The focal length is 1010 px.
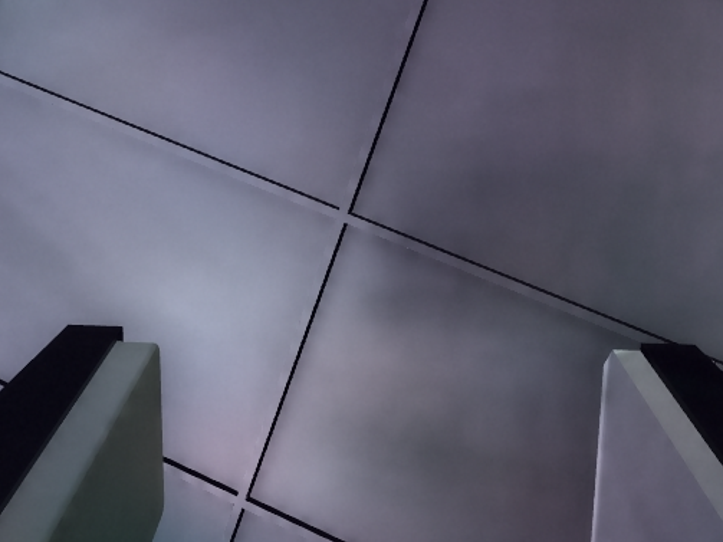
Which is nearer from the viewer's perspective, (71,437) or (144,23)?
(71,437)

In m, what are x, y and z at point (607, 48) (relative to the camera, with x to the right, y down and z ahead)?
(0.024, -0.022, 0.100)

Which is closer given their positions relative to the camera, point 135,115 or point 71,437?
point 71,437

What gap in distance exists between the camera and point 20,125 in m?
0.118

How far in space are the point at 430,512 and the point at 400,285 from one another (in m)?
0.025

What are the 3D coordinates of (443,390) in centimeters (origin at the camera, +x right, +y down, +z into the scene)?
(0.9, 1.3, 10.8)

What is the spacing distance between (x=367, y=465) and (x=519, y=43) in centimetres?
4.8

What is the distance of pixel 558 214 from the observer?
0.103 m

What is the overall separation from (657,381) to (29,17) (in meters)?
0.084

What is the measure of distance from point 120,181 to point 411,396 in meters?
0.041

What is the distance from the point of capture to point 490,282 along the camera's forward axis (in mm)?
106

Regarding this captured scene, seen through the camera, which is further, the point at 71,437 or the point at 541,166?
the point at 541,166

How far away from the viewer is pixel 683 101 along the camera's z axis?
3.88 inches

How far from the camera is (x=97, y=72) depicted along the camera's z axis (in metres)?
0.114

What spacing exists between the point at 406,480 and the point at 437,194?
0.104 ft

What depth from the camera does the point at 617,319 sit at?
0.336 ft

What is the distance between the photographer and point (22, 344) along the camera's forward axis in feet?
0.397

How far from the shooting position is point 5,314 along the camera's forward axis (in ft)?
0.397

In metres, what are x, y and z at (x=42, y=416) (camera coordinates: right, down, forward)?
(-0.019, 0.009, 0.060)

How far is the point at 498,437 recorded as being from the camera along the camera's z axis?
0.352 ft

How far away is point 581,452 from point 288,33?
0.178 ft
